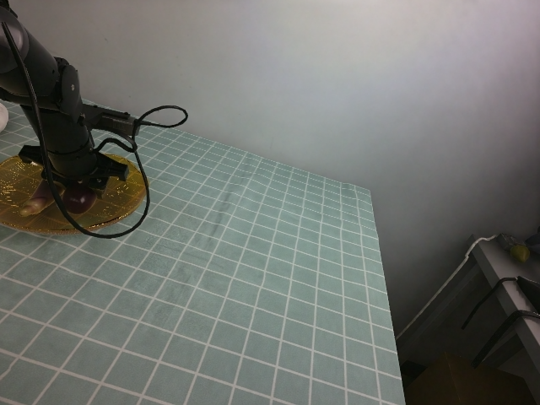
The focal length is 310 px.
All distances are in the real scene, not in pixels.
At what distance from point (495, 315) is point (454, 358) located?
0.861 feet

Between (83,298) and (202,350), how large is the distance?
0.576 ft

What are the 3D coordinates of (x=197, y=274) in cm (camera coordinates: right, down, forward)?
(-11.5, 11.5, 49.0)

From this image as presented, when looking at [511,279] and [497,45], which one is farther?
[511,279]

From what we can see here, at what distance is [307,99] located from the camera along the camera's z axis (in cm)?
80.1

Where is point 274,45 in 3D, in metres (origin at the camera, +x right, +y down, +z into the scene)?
(0.011, -0.383, 0.751)

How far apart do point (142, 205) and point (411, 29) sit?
68.8 cm

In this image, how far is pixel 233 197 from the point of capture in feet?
2.251

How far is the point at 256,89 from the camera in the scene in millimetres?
814

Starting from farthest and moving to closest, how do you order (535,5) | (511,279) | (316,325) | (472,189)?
(472,189) → (511,279) → (535,5) → (316,325)

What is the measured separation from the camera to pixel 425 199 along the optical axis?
882mm

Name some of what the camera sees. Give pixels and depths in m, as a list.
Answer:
- black bag (528, 288): 0.707 m

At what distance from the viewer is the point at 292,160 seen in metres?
0.898

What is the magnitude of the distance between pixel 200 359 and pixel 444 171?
2.517 feet

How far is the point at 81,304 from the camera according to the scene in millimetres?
403

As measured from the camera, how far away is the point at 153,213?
22.93 inches

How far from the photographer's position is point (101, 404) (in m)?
0.322

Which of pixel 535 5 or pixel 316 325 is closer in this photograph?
pixel 316 325
